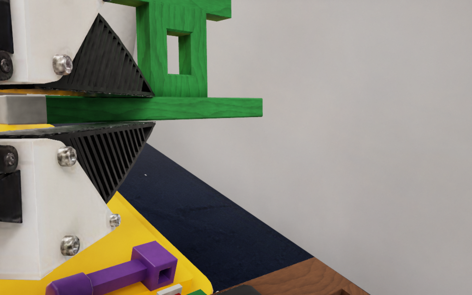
the purple toy at (x=151, y=262) vertical offset from gripper line, gripper frame: down 11.1 cm
the purple toy at (x=151, y=262) forward distance from tips along the gripper's pointing direction: 4.2 cm
